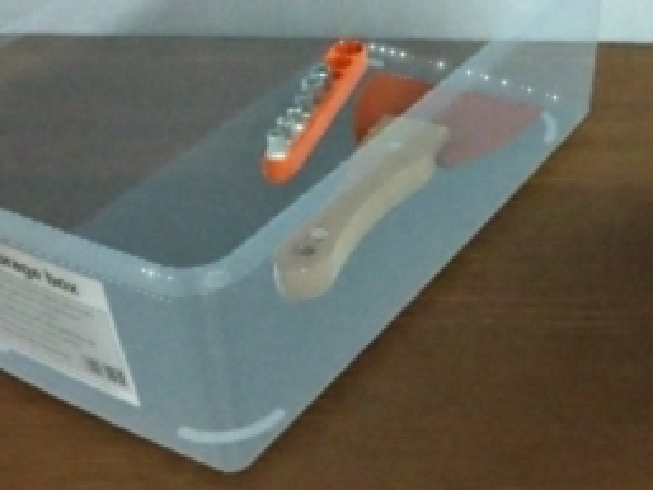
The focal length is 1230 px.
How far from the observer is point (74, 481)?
1.493ft

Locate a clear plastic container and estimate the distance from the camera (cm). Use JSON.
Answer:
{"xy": [133, 242], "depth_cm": 56.1}

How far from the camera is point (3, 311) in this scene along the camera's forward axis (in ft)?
1.515

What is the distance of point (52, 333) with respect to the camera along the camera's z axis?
0.450 m

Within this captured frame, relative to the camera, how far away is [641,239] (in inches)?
21.10

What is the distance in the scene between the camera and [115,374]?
441 mm

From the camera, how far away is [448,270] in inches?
20.90

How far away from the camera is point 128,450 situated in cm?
46.4

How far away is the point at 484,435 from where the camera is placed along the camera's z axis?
1.484 ft
